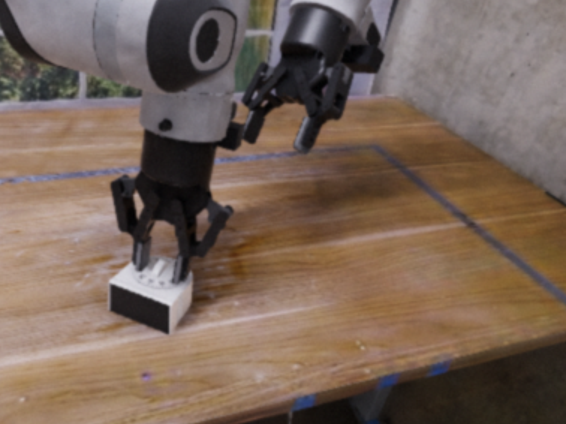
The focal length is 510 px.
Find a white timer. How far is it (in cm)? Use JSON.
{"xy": [166, 306], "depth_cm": 54.3}
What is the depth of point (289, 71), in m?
0.618
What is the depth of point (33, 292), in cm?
59.9
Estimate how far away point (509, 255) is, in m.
0.751
